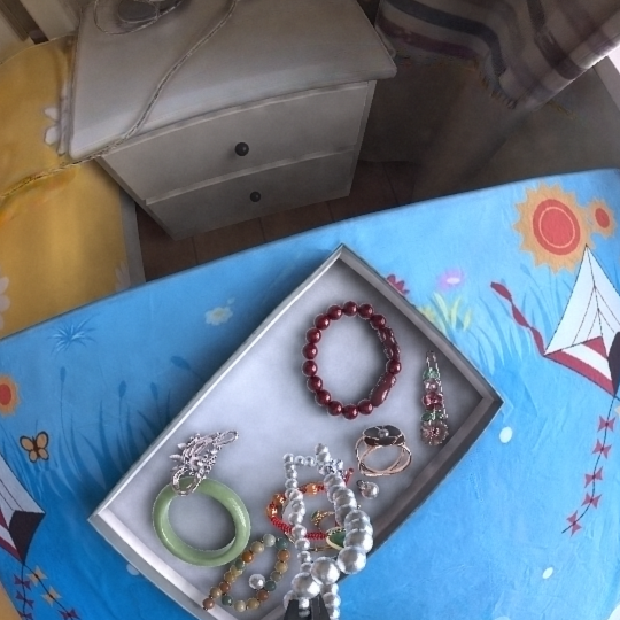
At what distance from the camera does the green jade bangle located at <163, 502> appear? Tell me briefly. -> Estimated at 0.256 m.
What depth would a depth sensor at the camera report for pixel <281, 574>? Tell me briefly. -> Roughly 0.262 m.
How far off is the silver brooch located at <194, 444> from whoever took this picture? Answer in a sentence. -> That's 0.272 m.
